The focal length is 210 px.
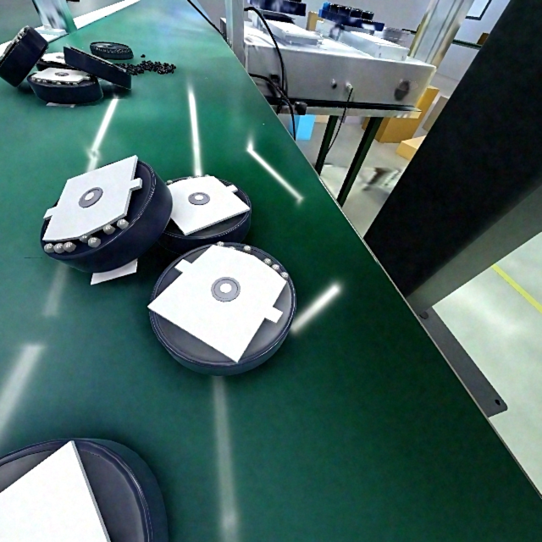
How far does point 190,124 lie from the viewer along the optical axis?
0.20 metres

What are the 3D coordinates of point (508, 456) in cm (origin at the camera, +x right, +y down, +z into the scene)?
(7.9, 6.2, 7.1)

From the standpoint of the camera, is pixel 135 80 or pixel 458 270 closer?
pixel 135 80

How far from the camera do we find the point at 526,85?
18.6cm

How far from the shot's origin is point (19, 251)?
97 mm

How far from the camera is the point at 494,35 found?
0.660ft

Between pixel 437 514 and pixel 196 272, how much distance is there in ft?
0.34

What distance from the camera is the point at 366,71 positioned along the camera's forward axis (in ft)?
2.29

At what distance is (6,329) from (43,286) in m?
0.02

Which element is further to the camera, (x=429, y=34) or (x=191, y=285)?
(x=429, y=34)

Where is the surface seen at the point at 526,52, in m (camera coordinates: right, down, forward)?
(0.219, -0.188, 0.184)

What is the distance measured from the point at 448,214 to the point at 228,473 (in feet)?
1.07

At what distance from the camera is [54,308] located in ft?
0.27

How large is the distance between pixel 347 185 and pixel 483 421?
4.439 feet

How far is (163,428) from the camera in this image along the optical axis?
0.212ft

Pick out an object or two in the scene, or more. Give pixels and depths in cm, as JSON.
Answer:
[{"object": "round black cover", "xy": [97, 51], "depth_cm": 30.6}, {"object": "light grey machine", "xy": [331, 71], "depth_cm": 67.3}]

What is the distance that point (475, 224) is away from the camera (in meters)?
0.24

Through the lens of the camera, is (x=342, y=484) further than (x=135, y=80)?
No
